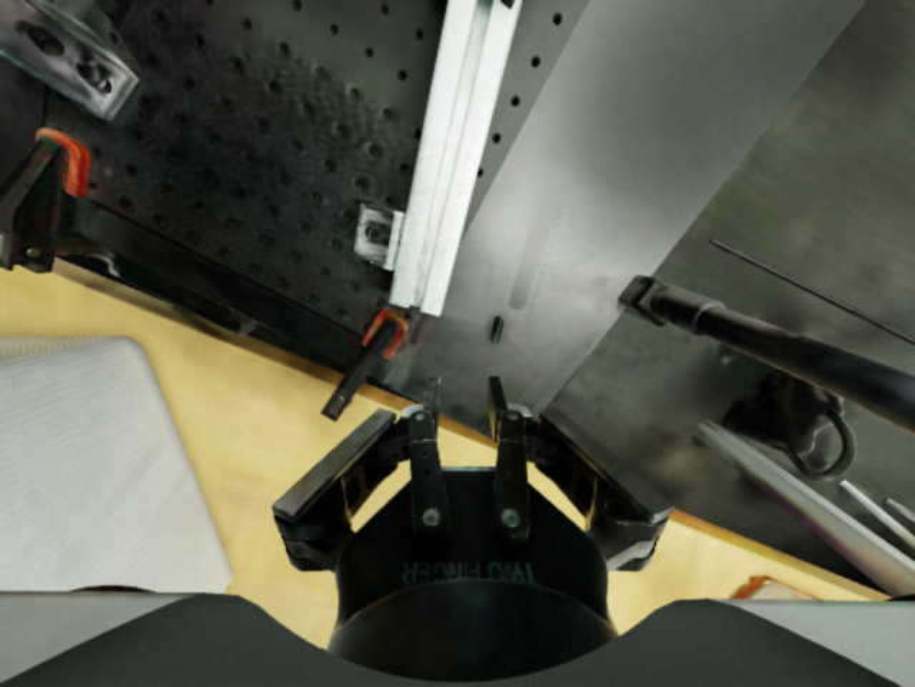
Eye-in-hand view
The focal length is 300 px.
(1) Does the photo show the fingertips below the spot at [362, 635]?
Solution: no
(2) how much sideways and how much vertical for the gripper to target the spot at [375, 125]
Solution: 0.064 metres left, 0.162 metres up
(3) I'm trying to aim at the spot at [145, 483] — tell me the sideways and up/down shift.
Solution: 0.317 metres left, 0.142 metres down
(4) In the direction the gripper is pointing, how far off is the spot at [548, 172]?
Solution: 0.105 metres
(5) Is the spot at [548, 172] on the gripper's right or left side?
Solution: right
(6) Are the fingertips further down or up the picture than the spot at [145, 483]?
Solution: up
